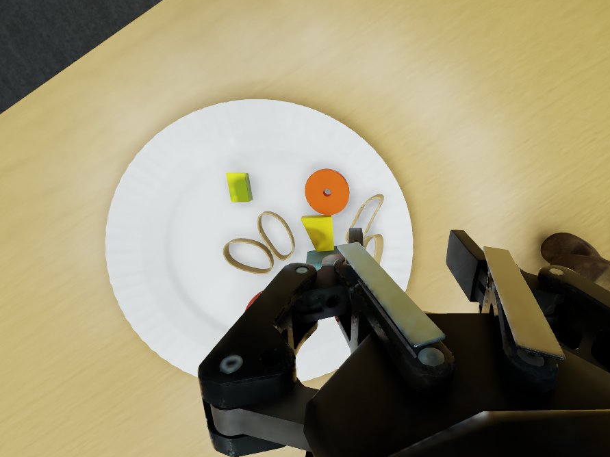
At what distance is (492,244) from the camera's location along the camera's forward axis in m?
0.249

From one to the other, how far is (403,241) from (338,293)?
135 mm

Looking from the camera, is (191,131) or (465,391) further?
(191,131)

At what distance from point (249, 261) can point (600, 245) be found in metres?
0.309

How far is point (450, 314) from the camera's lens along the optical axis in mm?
95

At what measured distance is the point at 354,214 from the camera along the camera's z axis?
0.824ft

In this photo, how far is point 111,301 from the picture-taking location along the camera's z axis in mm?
278

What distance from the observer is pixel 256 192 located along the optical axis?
254 mm

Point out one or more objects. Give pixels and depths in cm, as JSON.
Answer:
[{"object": "orange disc", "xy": [314, 194], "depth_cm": 23.9}, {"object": "rubber band", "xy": [262, 232], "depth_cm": 25.2}]

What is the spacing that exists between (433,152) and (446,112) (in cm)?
3.3

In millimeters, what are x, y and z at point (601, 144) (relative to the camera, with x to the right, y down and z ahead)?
(254, -72, 228)

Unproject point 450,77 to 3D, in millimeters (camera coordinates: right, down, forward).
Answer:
(117, -120, 230)

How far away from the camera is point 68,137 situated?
0.259 m

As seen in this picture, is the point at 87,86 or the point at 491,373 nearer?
the point at 491,373

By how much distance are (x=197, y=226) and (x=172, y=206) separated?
2.3 centimetres

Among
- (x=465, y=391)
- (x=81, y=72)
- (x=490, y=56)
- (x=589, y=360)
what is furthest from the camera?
(x=81, y=72)

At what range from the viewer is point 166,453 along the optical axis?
0.982ft

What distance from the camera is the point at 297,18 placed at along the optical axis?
232mm
